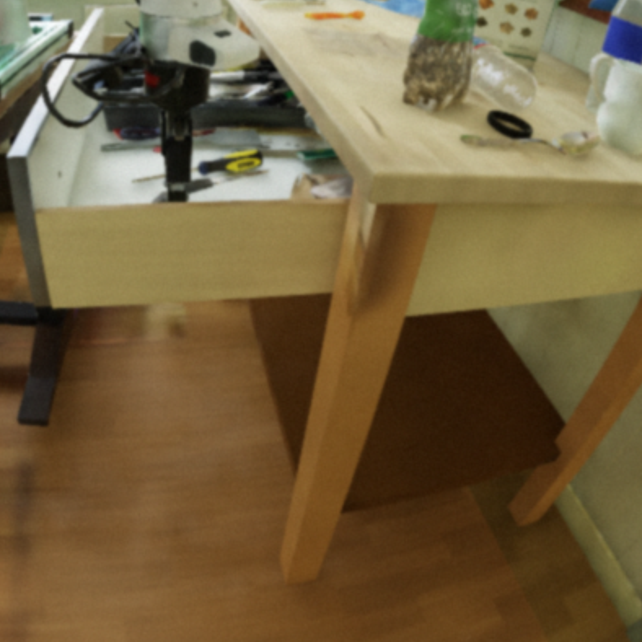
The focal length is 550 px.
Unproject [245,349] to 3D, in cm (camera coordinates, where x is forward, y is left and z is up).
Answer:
(150.8, 20.8, -8.0)

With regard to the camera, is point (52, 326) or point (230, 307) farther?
point (230, 307)

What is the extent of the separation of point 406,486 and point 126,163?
2.312 ft

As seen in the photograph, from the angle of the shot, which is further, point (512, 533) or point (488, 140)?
point (512, 533)

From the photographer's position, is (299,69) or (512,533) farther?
(512,533)

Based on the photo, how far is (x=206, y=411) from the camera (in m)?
1.328

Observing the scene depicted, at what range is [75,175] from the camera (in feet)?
2.360

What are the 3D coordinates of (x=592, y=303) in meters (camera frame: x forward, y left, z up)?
(1.088, -0.585, 0.023)

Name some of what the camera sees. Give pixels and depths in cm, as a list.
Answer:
- water bottle (624, 18): 56.4 cm
- white mug (636, 111): 51.0 cm
- green bag package (429, 82): 50.9 cm

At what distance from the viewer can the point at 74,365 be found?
1.358 metres

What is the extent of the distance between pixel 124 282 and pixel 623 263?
61.8cm

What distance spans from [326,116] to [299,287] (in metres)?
0.202

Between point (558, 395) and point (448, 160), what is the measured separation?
962mm

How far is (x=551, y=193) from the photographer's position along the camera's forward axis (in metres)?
0.460

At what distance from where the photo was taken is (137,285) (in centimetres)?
56.0

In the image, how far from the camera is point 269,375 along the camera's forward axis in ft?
3.572

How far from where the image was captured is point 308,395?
1.063m

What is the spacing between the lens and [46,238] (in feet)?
1.614
